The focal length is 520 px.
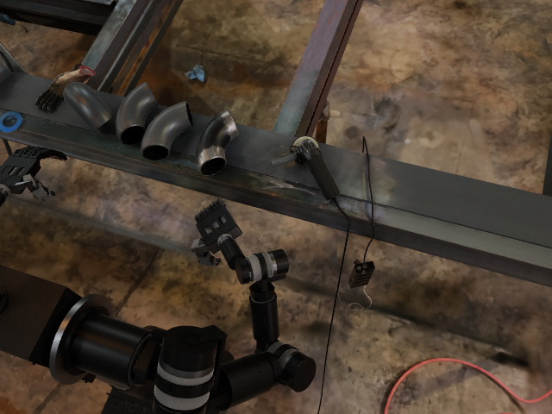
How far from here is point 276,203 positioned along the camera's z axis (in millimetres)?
2088

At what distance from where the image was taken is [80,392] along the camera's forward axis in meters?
2.874

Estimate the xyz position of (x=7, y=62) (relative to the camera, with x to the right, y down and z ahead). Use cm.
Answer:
(-122.2, -65.7, 234.8)

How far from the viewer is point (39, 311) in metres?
1.153

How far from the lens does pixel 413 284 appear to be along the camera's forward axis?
2.962m

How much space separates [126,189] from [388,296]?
182.6cm

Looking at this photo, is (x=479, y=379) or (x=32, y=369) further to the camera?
(x=32, y=369)

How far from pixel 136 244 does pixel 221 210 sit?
6.014 feet

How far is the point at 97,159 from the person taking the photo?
7.454 feet

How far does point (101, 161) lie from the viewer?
2.264 metres

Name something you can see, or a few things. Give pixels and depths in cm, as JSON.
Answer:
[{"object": "dark ribbed block", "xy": [359, 279], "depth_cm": 228.1}, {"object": "grey pipe elbow", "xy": [171, 120], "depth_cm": 200.7}, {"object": "angle grinder", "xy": [304, 152], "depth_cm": 189.3}, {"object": "blue disc", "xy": [15, 119], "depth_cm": 221.7}, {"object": "work glove", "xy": [60, 80], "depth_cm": 226.0}]

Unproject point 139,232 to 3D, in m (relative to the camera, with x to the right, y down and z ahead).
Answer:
(-0.871, 0.162, 3.288)

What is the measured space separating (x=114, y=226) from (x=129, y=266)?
12.37 inches

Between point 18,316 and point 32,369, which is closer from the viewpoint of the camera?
point 18,316

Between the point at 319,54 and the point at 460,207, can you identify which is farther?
the point at 319,54

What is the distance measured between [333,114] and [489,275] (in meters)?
1.290

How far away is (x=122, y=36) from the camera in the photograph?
2530mm

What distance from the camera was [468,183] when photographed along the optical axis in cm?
187.5
